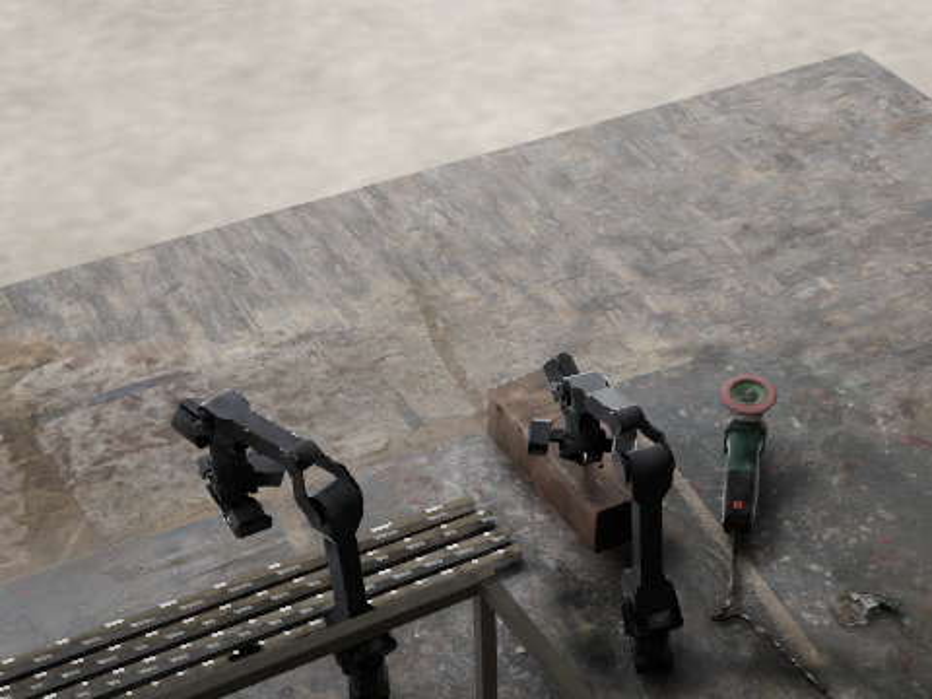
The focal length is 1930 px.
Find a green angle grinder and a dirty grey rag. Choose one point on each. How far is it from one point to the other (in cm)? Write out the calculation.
Green angle grinder: pixel (744, 443), depth ≈ 347.7 cm
Dirty grey rag: pixel (847, 604), depth ≈ 326.8 cm
Gap across the image ≈ 30.8 cm
Depth gap = 347.7 - 326.8 = 20.9 cm
Total distance = sqrt(gap across the image^2 + depth gap^2) = sqrt(30.8^2 + 20.9^2) = 37.2 cm
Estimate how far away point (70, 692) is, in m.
3.06
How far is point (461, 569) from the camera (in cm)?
328.6
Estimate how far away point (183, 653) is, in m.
3.13
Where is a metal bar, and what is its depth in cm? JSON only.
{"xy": [230, 612], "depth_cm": 319.7}
